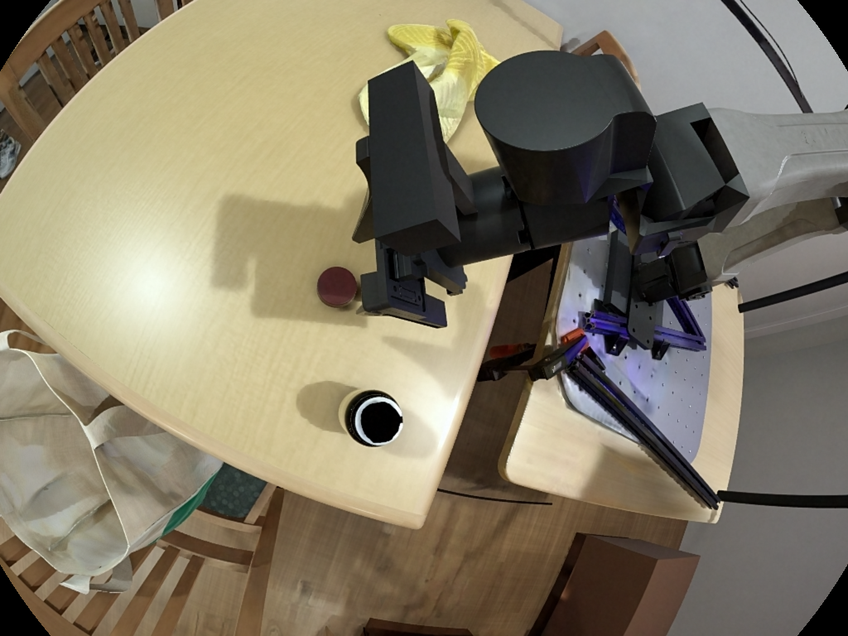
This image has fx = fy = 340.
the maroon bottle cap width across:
1.6 in.
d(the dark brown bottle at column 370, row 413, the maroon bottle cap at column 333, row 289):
5.0 in.
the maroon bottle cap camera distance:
12.7 in.
